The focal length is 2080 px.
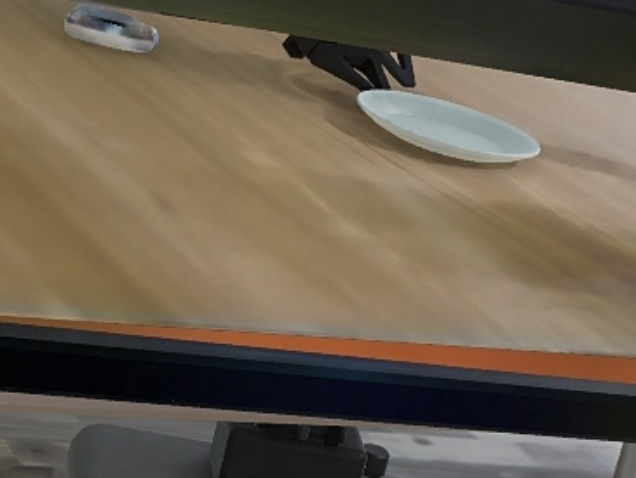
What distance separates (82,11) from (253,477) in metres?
0.781

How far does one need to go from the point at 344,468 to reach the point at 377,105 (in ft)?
2.483

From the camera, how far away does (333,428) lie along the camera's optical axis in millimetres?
2323

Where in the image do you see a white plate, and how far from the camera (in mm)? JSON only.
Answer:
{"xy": [513, 143], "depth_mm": 1680}

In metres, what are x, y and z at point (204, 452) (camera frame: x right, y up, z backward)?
(-0.133, -0.250, -2.452)

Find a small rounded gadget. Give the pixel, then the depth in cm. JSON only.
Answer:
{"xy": [126, 28], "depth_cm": 169.5}

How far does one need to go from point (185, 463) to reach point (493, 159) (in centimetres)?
91.0

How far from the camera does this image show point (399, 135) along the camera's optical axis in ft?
5.275

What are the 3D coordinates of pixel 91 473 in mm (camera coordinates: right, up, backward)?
(-252, -261, -2329)

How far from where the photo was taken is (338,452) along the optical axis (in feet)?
7.656

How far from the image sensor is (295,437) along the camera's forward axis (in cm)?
232.7

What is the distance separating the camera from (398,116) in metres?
1.684

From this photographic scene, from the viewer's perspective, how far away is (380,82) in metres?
1.718

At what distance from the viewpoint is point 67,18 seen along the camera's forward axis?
169.9 cm

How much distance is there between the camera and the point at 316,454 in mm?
2330
